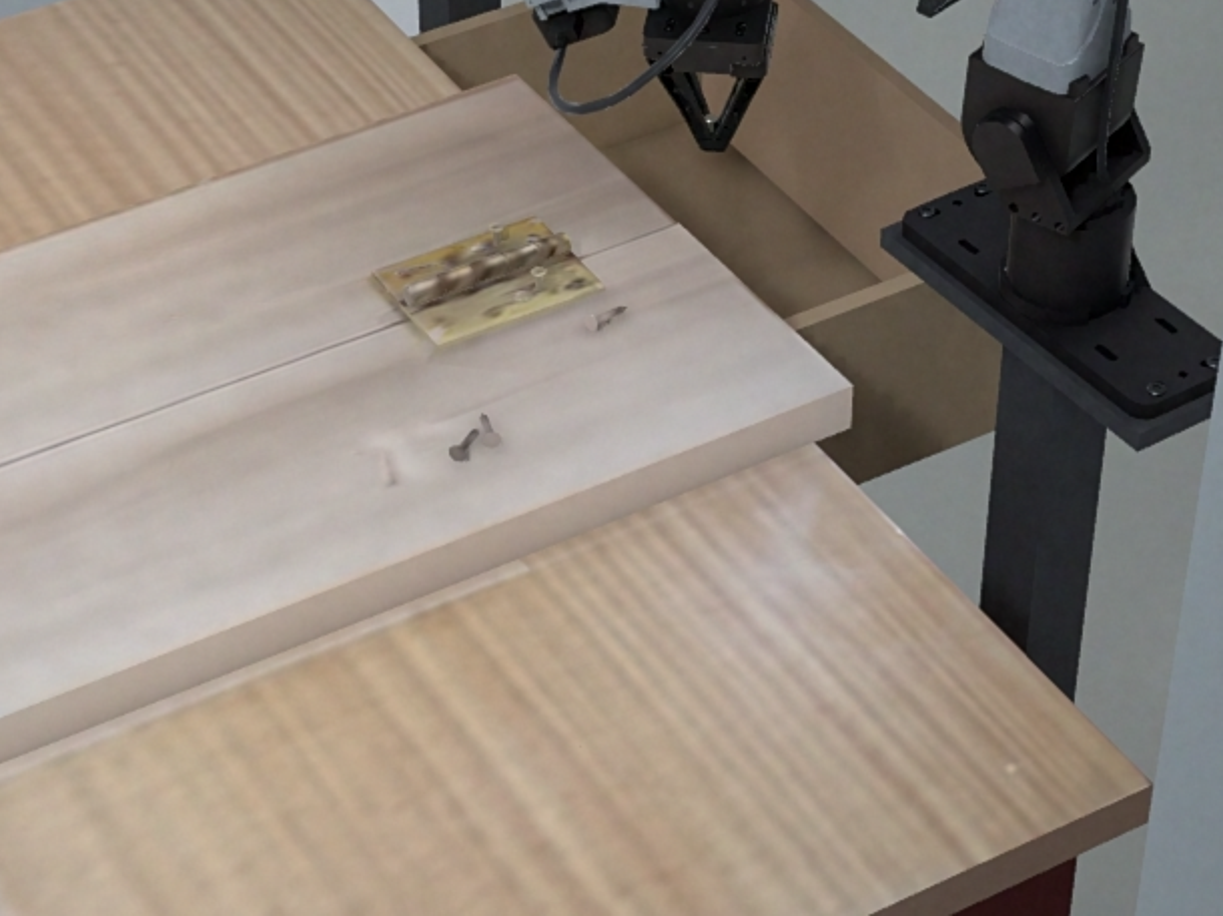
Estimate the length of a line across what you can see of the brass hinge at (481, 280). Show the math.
Actual size ≈ 9.8 cm
Edge pixels: (403, 308), (571, 249)
Size in pixels = √((571 − 403)² + (308 − 249)²) = 178 px
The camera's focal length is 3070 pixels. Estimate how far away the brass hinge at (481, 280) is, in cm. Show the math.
Distance = focal length × actual size / size in pixels = 3070 × 9.8 / 178 = 169.0 cm
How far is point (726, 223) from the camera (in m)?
2.016
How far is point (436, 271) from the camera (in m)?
1.640
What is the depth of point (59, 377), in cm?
158.5
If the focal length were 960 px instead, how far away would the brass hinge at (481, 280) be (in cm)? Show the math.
Distance = focal length × actual size / size in pixels = 960 × 9.8 / 178 = 52.9 cm
